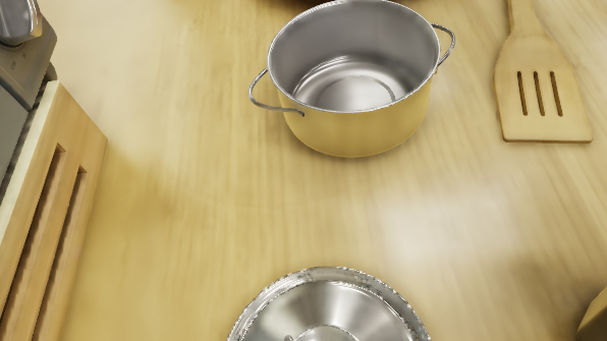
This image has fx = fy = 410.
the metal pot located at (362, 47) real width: 12.3 cm
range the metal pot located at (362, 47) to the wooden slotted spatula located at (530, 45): 13.5 cm
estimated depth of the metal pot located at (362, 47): 35.5 cm
